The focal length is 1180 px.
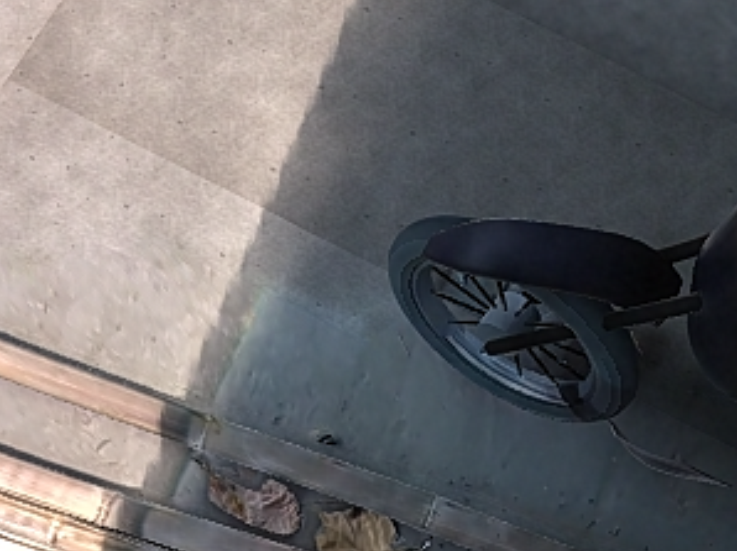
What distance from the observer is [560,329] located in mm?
2014

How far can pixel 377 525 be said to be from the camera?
227.1 cm

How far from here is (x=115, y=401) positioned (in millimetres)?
2241

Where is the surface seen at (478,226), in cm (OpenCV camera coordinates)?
(17.8, -7.9, 193.6)

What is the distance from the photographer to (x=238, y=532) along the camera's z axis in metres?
2.189

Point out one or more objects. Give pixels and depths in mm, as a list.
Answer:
- dry leaf (275,512): 2244 mm

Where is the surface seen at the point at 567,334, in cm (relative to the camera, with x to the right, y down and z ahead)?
(33.7, 10.2, 200.3)

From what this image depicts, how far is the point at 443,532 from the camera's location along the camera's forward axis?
7.324 feet

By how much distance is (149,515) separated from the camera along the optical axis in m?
2.170

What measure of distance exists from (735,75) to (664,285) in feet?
3.257

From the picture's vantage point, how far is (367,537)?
224.9 centimetres

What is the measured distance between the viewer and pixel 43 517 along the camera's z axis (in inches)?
84.66
